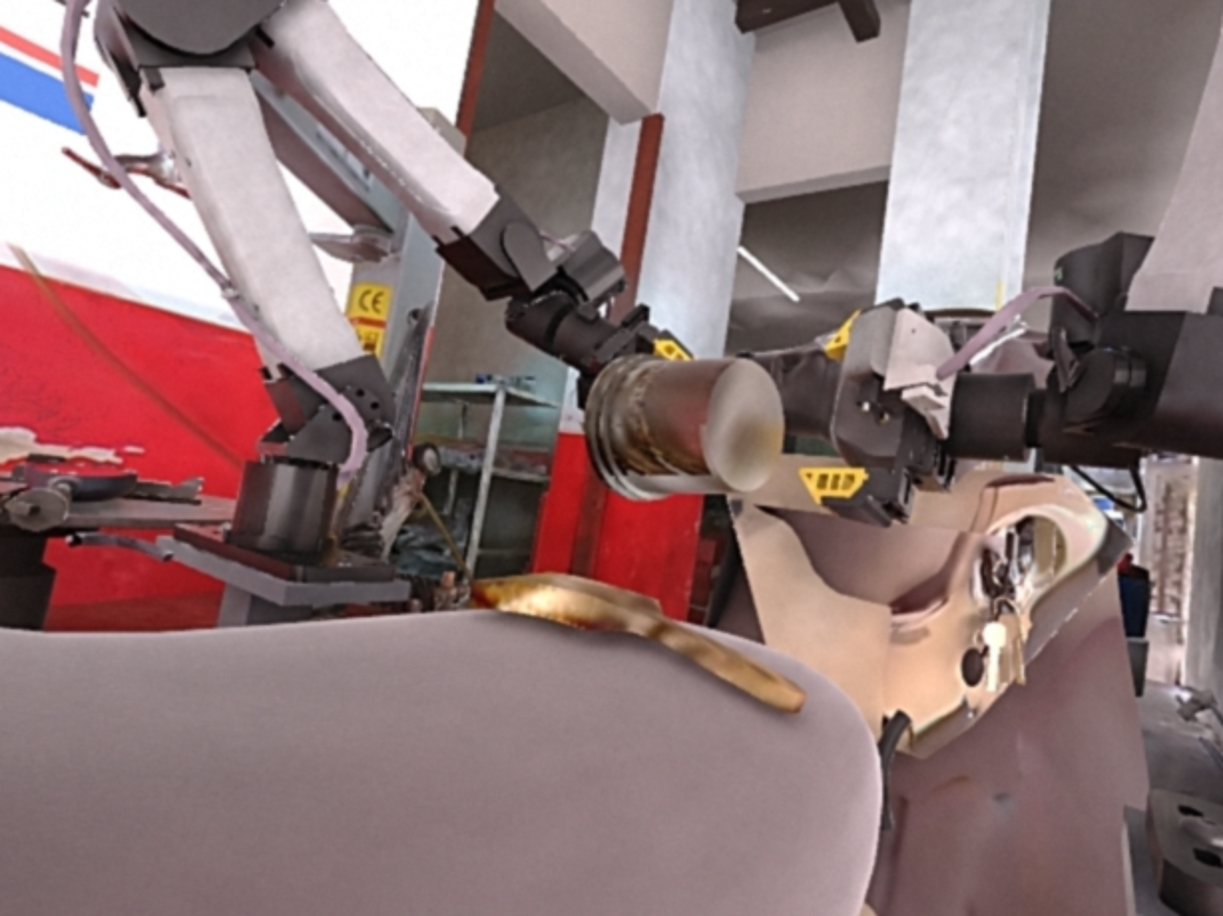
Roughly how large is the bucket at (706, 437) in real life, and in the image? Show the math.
Actual size: about 15.7 cm
Edges: (584, 423), (782, 435)
Apparent size = sqrt((782 - 584)^2 + (435 - 423)^2) = 198 px
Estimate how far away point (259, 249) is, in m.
0.425
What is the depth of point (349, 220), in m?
1.186
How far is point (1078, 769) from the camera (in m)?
0.549
